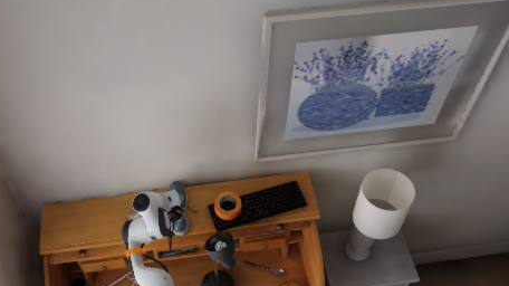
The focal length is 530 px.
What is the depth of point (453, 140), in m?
2.467
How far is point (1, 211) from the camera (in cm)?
223.0
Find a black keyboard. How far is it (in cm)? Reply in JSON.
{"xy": [293, 201], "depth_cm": 241.6}
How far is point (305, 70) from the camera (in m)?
2.015
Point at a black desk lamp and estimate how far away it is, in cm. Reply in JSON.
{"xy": [222, 250], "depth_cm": 219.1}
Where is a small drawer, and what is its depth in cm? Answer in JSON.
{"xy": [279, 239], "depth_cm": 255.4}
